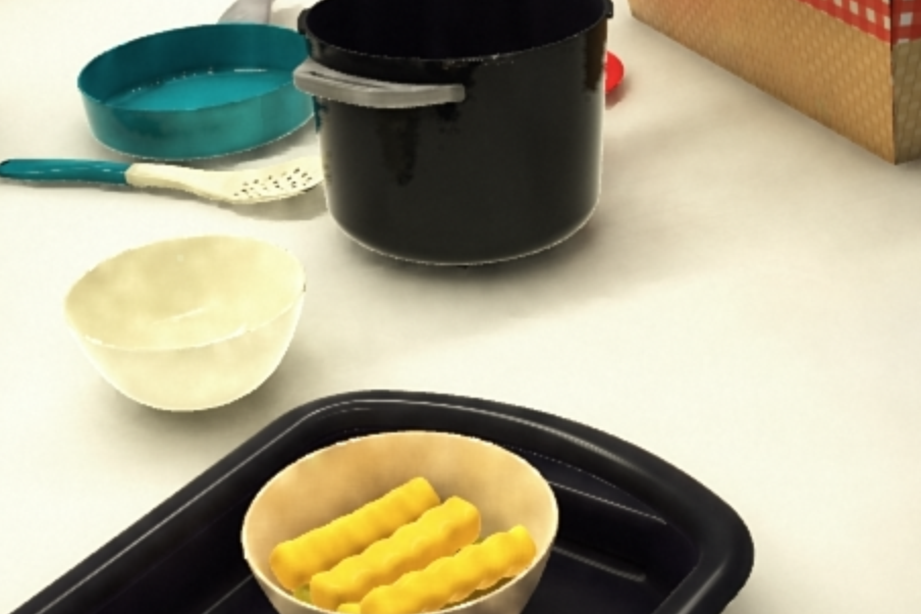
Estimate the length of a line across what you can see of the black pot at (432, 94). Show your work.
Real size ~ 10.8 cm
Opposite edges: (315, 131), (605, 100)
Apparent size = sqrt((605 - 315)**2 + (131 - 100)**2) = 292 px
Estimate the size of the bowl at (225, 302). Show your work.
Real size ~ 7.9 cm
Opposite edges: (65, 322), (297, 322)
Apparent size = 297 - 65 = 232 px
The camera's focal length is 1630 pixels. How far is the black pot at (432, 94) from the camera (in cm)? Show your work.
Distance = focal length * real size / apparent size = 1630 * 10.8 / 292 = 60.3 cm
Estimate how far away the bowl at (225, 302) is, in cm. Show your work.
Distance = focal length * real size / apparent size = 1630 * 7.9 / 232 = 55.5 cm
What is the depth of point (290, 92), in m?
0.733
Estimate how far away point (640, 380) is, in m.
0.545
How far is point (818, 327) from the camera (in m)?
0.563
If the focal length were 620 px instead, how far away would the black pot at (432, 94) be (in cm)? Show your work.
Distance = focal length * real size / apparent size = 620 * 10.8 / 292 = 22.9 cm
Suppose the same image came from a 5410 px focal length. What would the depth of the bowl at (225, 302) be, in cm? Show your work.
Distance = focal length * real size / apparent size = 5410 * 7.9 / 232 = 184.2 cm
